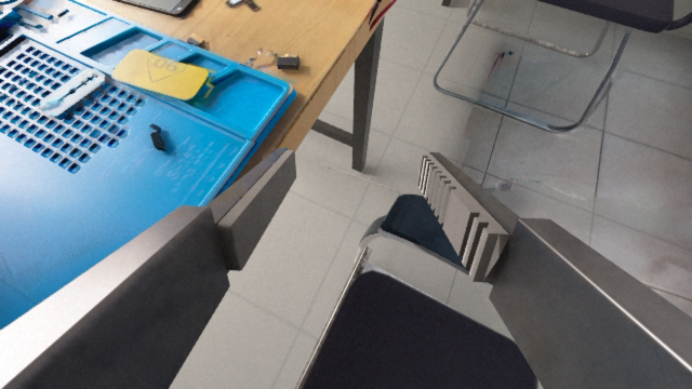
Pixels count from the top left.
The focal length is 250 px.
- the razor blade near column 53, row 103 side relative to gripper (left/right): left
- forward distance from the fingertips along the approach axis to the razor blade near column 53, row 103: 3 inches
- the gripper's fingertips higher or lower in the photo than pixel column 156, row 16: lower
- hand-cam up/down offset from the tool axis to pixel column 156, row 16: up: 3 inches
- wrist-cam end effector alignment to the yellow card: left: 5 inches and up: 1 inch
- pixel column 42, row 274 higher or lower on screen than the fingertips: lower
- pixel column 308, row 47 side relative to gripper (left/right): left
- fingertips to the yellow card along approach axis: 4 inches
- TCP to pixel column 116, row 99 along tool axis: 3 inches
